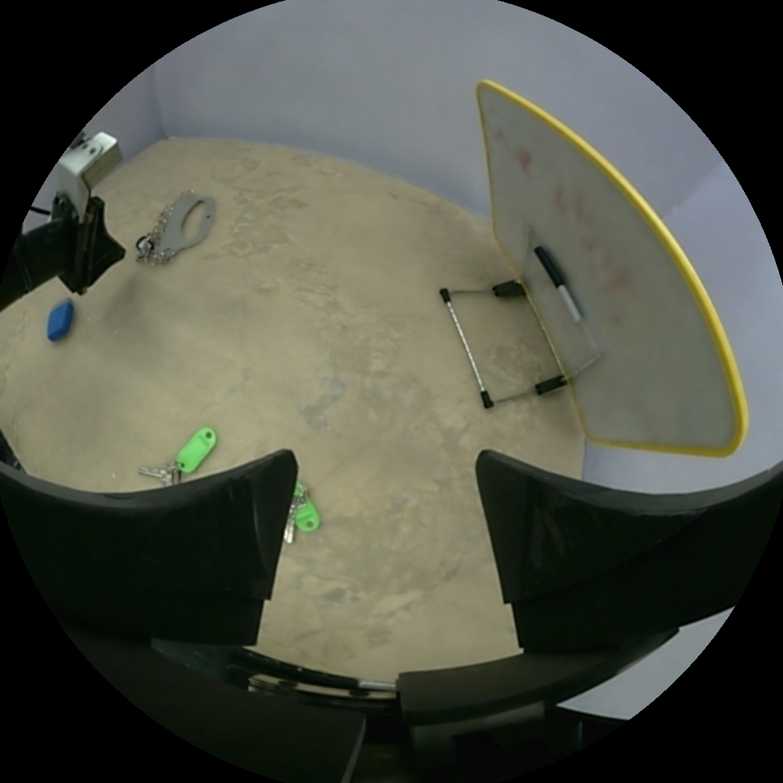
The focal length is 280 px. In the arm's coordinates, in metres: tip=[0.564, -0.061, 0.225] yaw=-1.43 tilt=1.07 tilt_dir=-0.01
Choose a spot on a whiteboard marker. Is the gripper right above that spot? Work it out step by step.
Whiteboard marker: pixel (574, 312)
Going straight down, the gripper lands at: (345, 466)
Offset right in the picture ≈ 0.190 m
Offset up in the picture ≈ 0.128 m
Picture right, in the arm's axes = (cos(yaw), sin(yaw)) = (cos(-1.43), sin(-1.43)) = (0.140, -0.990)
Picture up, in the arm's axes = (-sin(yaw), cos(yaw)) = (0.990, 0.140)
Move = offset right * picture right + offset up * picture up = 0.190 * (0.140, -0.990) + 0.128 * (0.990, 0.140) = (0.153, -0.170) m
Target = tip + move = (0.564, -0.061) + (0.153, -0.170) = (0.717, -0.231) m
Distance to move = sqrt(0.153^2 + (-0.170)^2) = 0.229 m
Lined up (within 0.02 m)? 0.229 >= 0.02, so no
